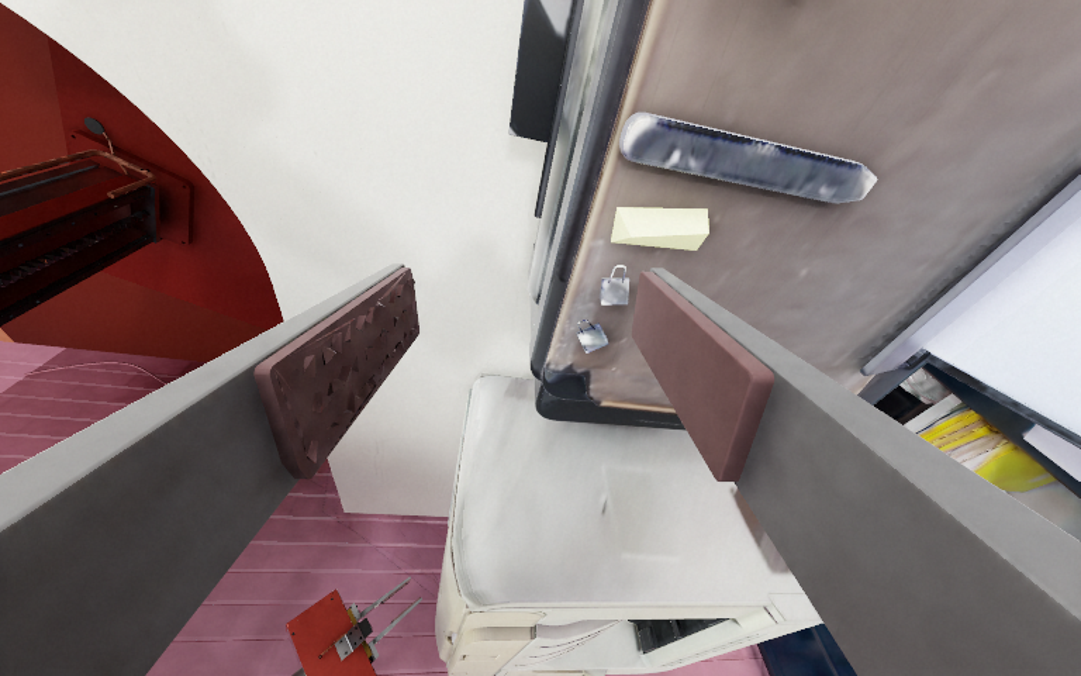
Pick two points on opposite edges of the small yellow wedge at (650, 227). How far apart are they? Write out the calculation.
Physical size ~ 4.6 cm
Endpoints: (613, 227), (709, 229)
Apparent size = sqrt((709 - 613)**2 + (229 - 227)**2) = 96 px
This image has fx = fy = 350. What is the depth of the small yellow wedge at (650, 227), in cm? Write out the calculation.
Distance from the camera = focal length * physical size / apparent size = 350 * 4.6 / 96 = 16.8 cm
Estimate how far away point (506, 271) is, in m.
0.375
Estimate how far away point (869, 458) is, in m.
0.032
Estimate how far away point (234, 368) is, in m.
0.042
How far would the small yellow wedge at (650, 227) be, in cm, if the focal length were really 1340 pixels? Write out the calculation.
Distance from the camera = focal length * physical size / apparent size = 1340 * 4.6 / 96 = 64.2 cm
